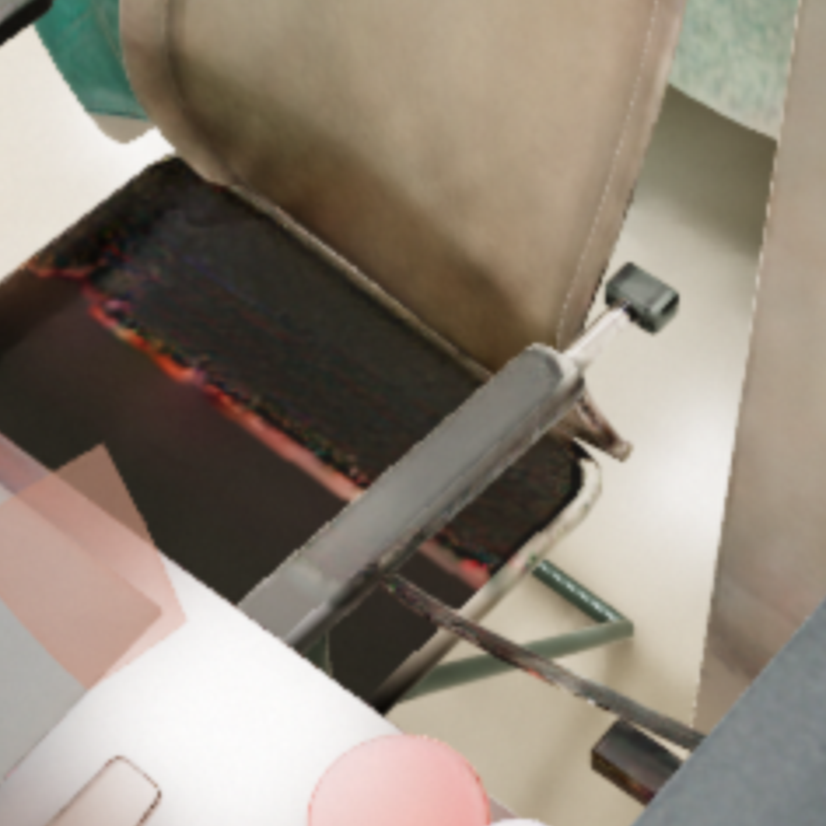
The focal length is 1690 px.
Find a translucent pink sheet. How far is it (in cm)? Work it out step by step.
Location: (85, 523)
Edges: (14, 615), (150, 534)
Size in pixels = √((150 - 14)² + (615 - 534)²) = 158 px
Real size ≈ 6.7 cm
Distance from the camera = focal length × real size / size in pixels = 1690 × 6.7 / 158 = 71.7 cm
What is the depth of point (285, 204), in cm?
136.0
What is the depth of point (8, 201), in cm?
196.3
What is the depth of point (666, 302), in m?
1.050
